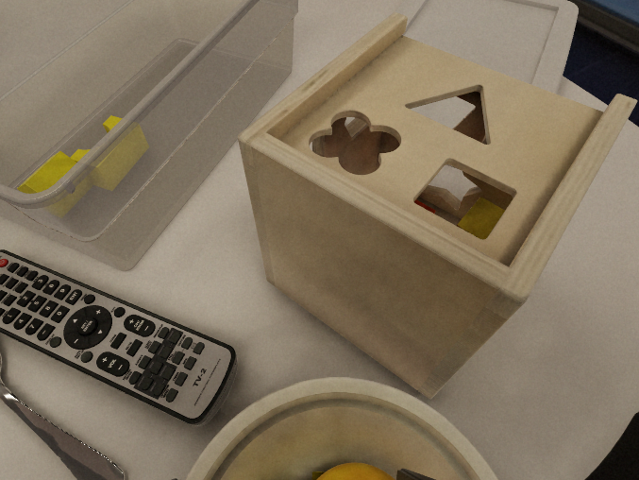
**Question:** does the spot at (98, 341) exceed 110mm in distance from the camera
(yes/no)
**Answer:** yes

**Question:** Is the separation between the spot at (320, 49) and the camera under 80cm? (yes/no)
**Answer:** yes

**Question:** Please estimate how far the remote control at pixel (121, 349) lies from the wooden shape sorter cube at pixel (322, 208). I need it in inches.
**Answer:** around 6.6in

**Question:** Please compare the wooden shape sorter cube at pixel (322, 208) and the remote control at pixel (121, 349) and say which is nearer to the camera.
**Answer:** the wooden shape sorter cube

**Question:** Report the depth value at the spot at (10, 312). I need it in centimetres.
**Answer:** around 26.7cm

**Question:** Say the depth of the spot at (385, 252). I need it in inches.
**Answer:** around 7.0in

